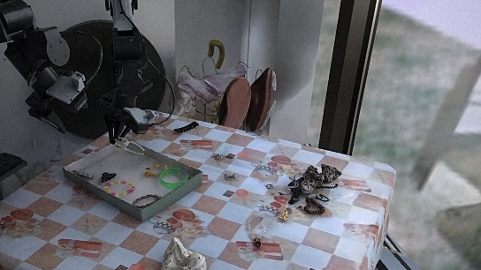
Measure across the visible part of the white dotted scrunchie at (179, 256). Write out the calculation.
Real size ≈ 8.7 cm
Edges: (162, 262), (205, 267)
Size in pixels = √((205 - 162)² + (267 - 262)²) = 43 px
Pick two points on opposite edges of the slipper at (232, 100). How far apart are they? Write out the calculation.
Real size ≈ 9.9 cm
Edges: (222, 97), (248, 105)
Size in pixels = √((248 - 222)² + (105 - 97)²) = 27 px
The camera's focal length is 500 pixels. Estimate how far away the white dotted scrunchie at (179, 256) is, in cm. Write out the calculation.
Distance = focal length × real size / size in pixels = 500 × 8.7 / 43 = 101.2 cm
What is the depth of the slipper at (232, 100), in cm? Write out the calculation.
Distance = focal length × real size / size in pixels = 500 × 9.9 / 27 = 183.3 cm
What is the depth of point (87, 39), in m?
1.874
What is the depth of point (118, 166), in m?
1.331
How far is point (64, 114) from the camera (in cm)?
200.4
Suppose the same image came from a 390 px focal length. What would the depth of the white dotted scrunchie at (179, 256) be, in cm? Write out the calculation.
Distance = focal length × real size / size in pixels = 390 × 8.7 / 43 = 78.9 cm
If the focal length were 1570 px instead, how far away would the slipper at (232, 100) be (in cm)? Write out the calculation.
Distance = focal length × real size / size in pixels = 1570 × 9.9 / 27 = 575.7 cm
